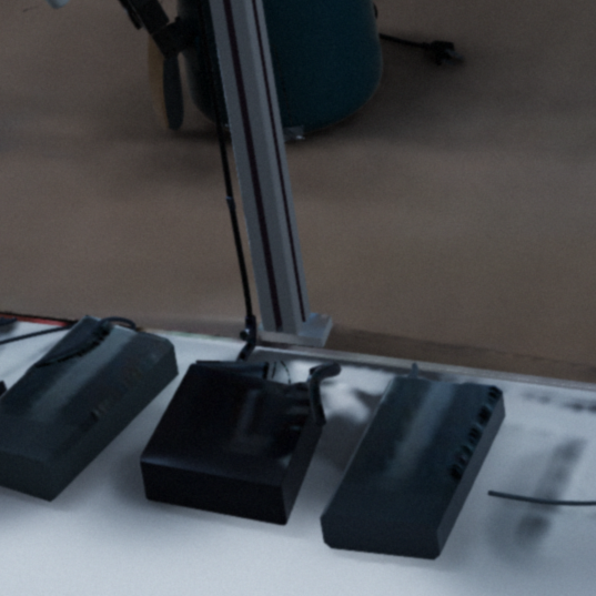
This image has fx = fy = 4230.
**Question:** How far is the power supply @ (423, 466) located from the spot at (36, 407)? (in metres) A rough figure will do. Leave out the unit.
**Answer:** 0.4

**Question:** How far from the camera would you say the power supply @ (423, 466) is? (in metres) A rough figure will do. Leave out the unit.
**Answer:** 4.2

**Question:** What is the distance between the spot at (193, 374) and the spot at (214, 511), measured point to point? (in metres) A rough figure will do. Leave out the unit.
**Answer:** 0.2

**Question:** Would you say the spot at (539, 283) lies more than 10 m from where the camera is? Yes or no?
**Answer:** no

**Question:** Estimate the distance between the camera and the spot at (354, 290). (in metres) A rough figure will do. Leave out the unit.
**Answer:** 4.6

